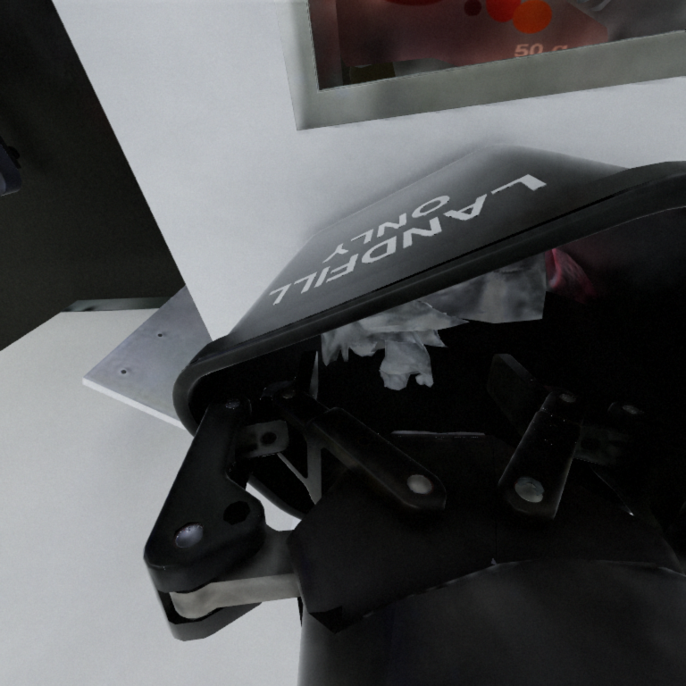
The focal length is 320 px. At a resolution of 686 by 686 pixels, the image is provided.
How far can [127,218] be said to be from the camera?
119.0 cm

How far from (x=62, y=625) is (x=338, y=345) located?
0.677 m

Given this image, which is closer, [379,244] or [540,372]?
[379,244]

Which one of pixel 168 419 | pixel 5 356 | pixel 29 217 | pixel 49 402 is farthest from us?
pixel 29 217

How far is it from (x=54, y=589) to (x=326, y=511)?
0.758 m

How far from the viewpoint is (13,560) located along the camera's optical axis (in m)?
0.578

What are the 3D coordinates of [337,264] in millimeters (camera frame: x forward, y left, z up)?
(138, 2, 34)

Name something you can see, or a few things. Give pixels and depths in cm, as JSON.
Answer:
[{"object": "crumpled paper", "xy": [410, 352], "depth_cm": 19.3}]

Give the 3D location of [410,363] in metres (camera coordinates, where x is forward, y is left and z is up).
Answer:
(0.192, -0.041, -0.013)

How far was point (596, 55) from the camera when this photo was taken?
16.2 centimetres

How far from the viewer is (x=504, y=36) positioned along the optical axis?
287mm

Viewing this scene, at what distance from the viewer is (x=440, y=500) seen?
0.229 feet

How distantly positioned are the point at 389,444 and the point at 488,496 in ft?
0.086

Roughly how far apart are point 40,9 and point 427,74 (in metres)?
1.319

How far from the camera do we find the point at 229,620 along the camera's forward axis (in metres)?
0.073

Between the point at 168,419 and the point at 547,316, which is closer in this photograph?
the point at 547,316

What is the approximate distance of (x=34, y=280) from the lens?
144.7 centimetres

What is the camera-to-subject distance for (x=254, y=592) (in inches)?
2.71
